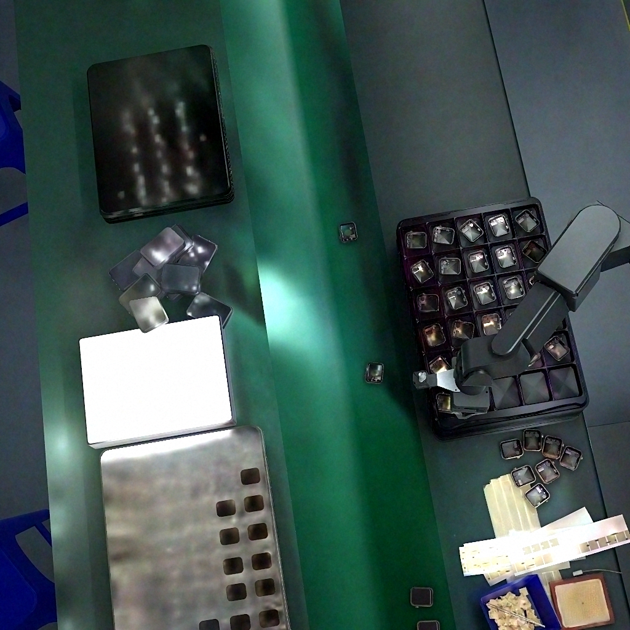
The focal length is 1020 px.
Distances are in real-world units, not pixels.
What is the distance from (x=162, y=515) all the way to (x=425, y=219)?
82.0 cm

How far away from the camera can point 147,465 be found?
2119mm

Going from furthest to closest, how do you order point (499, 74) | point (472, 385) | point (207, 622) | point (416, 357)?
1. point (499, 74)
2. point (416, 357)
3. point (207, 622)
4. point (472, 385)

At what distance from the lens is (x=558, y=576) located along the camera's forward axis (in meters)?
2.024

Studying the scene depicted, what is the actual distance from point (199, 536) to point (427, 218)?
809 millimetres

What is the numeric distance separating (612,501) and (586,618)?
65.1 centimetres

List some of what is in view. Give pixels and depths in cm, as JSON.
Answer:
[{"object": "white card sheet strip", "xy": [583, 544], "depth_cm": 203.3}, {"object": "case", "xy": [424, 594], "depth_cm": 202.7}, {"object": "blue plastic bin", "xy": [537, 592], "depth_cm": 199.4}]

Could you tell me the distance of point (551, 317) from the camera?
1.764 metres

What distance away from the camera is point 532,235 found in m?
2.115

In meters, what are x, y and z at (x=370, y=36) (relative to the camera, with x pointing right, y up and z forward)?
(0.131, 0.662, 2.424)

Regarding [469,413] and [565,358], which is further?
[565,358]

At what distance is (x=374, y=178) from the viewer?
7.592 ft

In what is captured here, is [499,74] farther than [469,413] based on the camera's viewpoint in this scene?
Yes

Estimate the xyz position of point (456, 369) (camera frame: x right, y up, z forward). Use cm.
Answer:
(25.3, -9.7, 182.5)

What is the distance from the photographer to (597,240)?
174.3cm

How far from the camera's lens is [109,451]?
213.4 cm

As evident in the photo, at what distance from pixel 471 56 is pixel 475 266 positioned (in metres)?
0.572

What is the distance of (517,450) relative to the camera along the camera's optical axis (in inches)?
82.82
